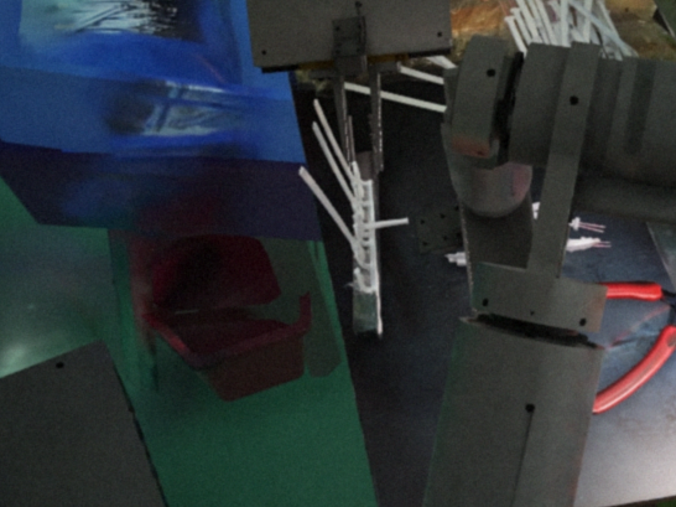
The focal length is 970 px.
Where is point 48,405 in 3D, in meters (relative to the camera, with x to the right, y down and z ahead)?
(-0.349, 0.184, 1.175)

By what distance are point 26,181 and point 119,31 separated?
9.08 inches

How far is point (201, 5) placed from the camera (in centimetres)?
128.5

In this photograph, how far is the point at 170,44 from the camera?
46.16 inches

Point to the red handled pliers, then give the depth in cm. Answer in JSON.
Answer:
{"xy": [607, 399], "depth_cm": 69.4}

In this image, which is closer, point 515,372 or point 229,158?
point 515,372

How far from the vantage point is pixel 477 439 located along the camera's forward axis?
43.2 cm

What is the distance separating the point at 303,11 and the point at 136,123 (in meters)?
0.428

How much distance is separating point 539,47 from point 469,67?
0.034m

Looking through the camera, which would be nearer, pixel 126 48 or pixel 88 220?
pixel 126 48

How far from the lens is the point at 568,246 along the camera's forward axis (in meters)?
0.749

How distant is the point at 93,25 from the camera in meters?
1.214

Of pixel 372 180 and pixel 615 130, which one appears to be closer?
pixel 615 130

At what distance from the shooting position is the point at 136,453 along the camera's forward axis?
3.721ft

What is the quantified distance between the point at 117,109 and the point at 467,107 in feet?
2.546

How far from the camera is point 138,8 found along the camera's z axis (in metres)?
1.242

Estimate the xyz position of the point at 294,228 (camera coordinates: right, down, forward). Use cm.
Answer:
(-5.9, -3.3, 129.3)

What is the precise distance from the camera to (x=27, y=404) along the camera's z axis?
46.32 inches
